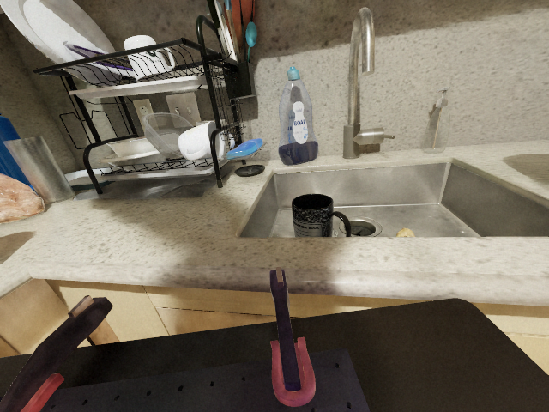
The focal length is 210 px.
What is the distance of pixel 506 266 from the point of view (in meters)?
0.243

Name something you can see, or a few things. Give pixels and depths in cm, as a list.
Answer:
- metallic tumbler (51, 175): 62.2 cm
- sink faucet (368, 47): 42.7 cm
- dish soap bottle (297, 123): 65.6 cm
- clear plastic container (162, 136): 66.9 cm

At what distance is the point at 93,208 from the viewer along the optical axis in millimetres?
569

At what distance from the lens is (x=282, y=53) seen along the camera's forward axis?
0.659 metres

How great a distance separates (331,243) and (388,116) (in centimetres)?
58.0

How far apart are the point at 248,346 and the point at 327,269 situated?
12.5cm

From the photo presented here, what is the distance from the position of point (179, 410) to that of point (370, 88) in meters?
0.811

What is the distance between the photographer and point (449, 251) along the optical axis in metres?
0.274

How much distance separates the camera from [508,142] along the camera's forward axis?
26.11 inches

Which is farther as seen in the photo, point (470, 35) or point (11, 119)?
point (11, 119)

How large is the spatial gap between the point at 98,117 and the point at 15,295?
2.497 feet

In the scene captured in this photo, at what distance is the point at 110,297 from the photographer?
0.390 meters

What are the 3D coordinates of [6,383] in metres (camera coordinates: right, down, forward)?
(-0.253, 0.167, 0.200)

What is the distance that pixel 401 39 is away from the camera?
1.961 ft

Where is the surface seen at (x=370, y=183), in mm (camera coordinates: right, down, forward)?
(304, -72, 675)

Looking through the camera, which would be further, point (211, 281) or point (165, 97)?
point (165, 97)

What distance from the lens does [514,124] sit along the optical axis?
2.110ft

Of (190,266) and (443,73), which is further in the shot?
(443,73)
